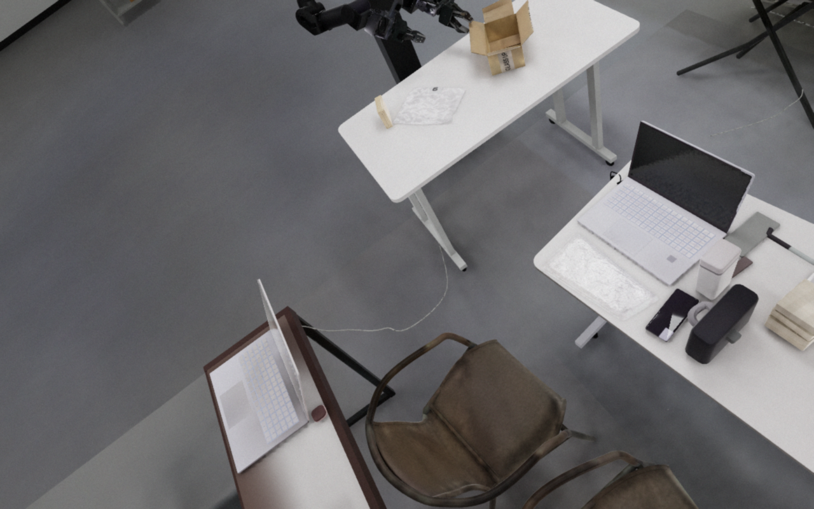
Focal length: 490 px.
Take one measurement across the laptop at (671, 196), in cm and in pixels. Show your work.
Real span ≈ 37.1 cm
Edges: (631, 259), (702, 148)
Span in pixels = √((702 - 631)² + (259 - 148)²) = 132 px
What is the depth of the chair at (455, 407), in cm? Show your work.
Real span ≈ 52.8 cm
Edges: (417, 350), (509, 487)
Span in pixels = √((509 - 417)² + (487 - 350)²) = 165 px
Distance from the camera = focal length · real span / span in pixels = 490 · 52.8 / 165 = 156.8 cm
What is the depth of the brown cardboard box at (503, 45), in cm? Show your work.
Real span ≈ 30.8 cm
Edges: (495, 2), (508, 71)
Span in pixels = √((508 - 495)² + (71 - 2)²) = 70 px
Distance from the camera = focal length · real span / span in pixels = 490 · 30.8 / 70 = 215.6 cm
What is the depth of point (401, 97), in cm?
219.8
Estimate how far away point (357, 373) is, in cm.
247.0
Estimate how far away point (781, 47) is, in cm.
216.4
